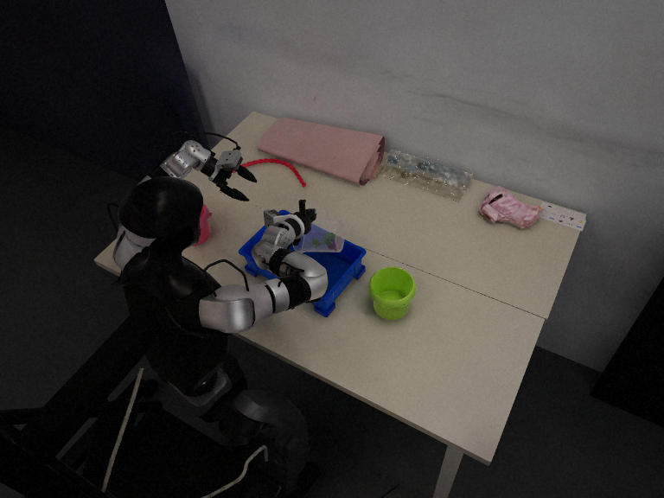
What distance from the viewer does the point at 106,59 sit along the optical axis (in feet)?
7.390

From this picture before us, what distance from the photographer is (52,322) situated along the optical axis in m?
2.335

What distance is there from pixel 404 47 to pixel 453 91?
7.28 inches

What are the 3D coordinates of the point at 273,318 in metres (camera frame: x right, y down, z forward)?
(-0.153, 0.182, 1.365)

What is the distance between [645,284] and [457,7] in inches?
39.88

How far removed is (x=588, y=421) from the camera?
1.894m

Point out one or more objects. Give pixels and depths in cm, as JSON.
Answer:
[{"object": "pink rectangular slab", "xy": [313, 143], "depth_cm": 175.3}, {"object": "green bucket", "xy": [398, 292], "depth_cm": 139.0}, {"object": "paper slip", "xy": [552, 214], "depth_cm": 153.4}, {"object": "clear plastic bag", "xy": [431, 171], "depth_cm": 165.2}]

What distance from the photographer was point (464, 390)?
3.949 feet

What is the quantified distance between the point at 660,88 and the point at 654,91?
0.013 metres

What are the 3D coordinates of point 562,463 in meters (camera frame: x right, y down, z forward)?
(0.797, 0.743, 1.806)

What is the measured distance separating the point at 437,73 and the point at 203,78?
968mm

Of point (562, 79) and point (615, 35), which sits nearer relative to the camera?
point (615, 35)

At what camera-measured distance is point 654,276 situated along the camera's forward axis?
157.4 cm

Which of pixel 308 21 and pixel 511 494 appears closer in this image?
pixel 308 21

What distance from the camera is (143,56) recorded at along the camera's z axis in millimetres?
2110

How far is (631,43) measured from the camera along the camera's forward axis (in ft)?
3.833

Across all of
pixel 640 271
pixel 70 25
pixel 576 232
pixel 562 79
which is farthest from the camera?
pixel 70 25

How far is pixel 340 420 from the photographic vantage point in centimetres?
195.7
